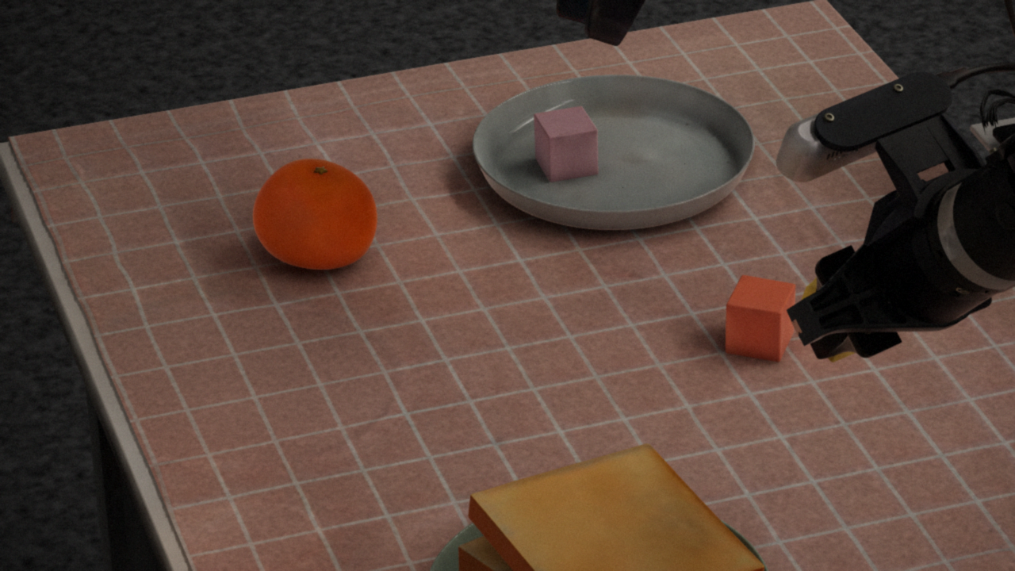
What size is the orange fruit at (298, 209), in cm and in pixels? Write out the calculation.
Real size: about 7.6 cm
Opposite edges: (255, 199), (375, 229)
Apparent size = sqrt((375 - 255)^2 + (229 - 199)^2) = 124 px
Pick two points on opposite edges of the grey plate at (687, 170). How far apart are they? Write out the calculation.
Real size: about 18.1 cm
Opposite edges: (473, 152), (754, 152)
Apparent size = 754 - 473 = 281 px
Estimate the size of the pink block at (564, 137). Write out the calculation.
Real size: about 4.7 cm
Opposite edges: (560, 109), (572, 179)
Apparent size = sqrt((572 - 560)^2 + (179 - 109)^2) = 71 px
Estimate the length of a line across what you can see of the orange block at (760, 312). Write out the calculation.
Real size: about 4.8 cm
Opposite edges: (753, 357), (766, 279)
Apparent size = sqrt((766 - 753)^2 + (357 - 279)^2) = 79 px
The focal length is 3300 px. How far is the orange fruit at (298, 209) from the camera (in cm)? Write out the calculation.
Depth = focal length * real size / apparent size = 3300 * 7.6 / 124 = 202.3 cm
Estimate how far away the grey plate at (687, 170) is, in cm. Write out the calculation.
Depth = focal length * real size / apparent size = 3300 * 18.1 / 281 = 212.6 cm
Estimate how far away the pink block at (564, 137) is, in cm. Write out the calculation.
Depth = focal length * real size / apparent size = 3300 * 4.7 / 71 = 218.5 cm
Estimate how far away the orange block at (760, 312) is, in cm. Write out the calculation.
Depth = focal length * real size / apparent size = 3300 * 4.8 / 79 = 200.5 cm
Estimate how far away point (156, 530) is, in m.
1.814
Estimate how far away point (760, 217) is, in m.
2.087
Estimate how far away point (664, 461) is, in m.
1.748
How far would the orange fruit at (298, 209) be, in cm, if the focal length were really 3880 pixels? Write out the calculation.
Depth = focal length * real size / apparent size = 3880 * 7.6 / 124 = 237.8 cm
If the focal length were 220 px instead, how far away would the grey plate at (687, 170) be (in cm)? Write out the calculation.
Depth = focal length * real size / apparent size = 220 * 18.1 / 281 = 14.2 cm
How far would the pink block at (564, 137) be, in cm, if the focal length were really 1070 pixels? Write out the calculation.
Depth = focal length * real size / apparent size = 1070 * 4.7 / 71 = 70.8 cm
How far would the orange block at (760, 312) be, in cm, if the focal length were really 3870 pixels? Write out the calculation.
Depth = focal length * real size / apparent size = 3870 * 4.8 / 79 = 235.1 cm
